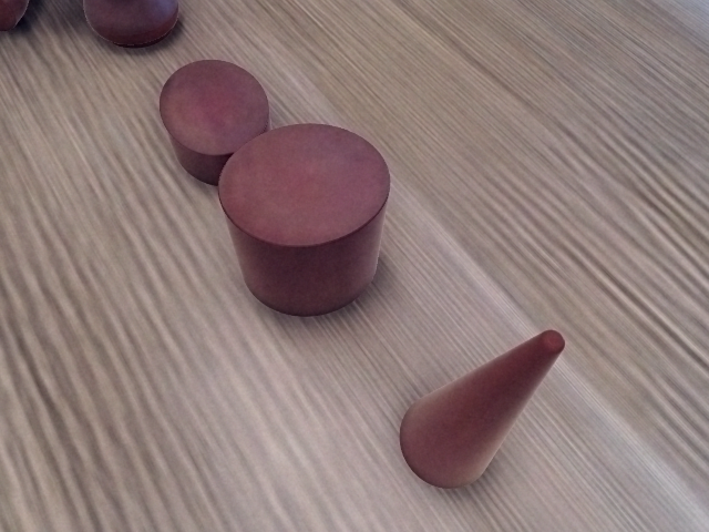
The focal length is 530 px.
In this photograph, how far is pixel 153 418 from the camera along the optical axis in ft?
0.454

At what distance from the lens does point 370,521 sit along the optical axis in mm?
129

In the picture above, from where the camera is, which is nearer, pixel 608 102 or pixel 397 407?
pixel 397 407

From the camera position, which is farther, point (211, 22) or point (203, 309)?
point (211, 22)

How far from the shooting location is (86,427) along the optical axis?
0.137 m

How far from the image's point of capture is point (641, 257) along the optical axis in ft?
0.552

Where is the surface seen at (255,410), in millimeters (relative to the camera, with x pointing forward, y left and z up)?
(140, 26, -38)

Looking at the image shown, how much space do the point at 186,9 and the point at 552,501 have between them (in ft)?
0.708

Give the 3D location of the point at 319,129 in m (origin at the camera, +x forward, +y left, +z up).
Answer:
(0.135, 0.009, 0.035)

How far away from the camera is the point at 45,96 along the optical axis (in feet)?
0.621

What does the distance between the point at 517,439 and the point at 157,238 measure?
0.390 ft

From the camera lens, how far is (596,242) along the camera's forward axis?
0.559 feet

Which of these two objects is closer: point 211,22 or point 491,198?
point 491,198

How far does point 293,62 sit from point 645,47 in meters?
0.142

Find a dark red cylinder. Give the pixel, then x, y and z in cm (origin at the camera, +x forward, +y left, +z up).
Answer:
(317, 233), at (12.0, 0.8, 0.7)

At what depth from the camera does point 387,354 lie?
0.149m

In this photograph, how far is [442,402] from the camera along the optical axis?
0.360ft

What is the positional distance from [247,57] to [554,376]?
0.513 feet

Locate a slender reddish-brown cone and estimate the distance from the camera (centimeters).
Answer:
(438, 442), 11.5 centimeters
